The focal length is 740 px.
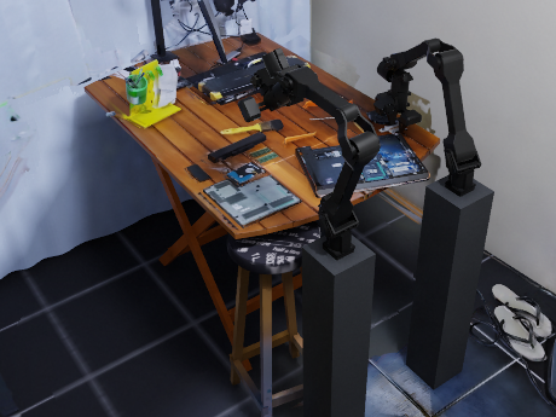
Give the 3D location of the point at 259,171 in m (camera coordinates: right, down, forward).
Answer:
(-0.058, -0.115, 2.265)

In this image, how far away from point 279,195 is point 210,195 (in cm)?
20.3

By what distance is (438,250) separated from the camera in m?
2.271

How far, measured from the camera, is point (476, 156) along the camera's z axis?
212.2cm

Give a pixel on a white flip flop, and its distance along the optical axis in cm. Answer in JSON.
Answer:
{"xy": [545, 330], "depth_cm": 278.7}

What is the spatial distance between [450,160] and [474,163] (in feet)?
0.236

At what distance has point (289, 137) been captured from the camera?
2.393m

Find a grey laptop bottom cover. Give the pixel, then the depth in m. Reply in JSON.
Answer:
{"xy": [247, 210], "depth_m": 2.110}

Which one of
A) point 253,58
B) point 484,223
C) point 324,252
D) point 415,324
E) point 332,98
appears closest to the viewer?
point 332,98

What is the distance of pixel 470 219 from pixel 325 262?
50.6 centimetres

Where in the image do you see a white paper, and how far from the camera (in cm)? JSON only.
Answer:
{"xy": [171, 91], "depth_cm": 260.6}

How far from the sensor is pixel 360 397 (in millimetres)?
2312

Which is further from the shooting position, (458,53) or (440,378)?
(440,378)

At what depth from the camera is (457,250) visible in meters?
2.215

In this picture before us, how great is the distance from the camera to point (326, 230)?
1.901m

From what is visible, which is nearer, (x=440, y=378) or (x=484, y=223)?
(x=484, y=223)

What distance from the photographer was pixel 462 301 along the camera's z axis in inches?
94.33

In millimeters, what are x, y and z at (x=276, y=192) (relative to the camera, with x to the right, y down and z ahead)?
(-5, -47, 2180)

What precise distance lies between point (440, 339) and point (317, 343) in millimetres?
515

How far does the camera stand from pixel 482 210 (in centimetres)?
218.6
